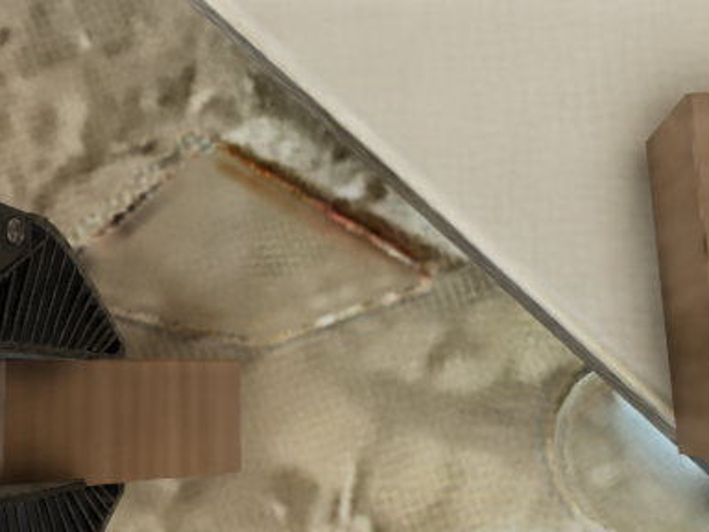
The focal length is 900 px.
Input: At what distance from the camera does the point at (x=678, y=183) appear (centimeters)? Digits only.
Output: 12.9
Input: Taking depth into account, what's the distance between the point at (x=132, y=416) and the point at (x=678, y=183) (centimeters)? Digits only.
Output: 11.2
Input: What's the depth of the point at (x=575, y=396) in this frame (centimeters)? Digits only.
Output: 20.8
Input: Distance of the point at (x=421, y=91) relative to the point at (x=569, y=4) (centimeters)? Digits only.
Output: 2.9
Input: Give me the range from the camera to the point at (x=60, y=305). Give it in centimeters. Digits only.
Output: 16.6
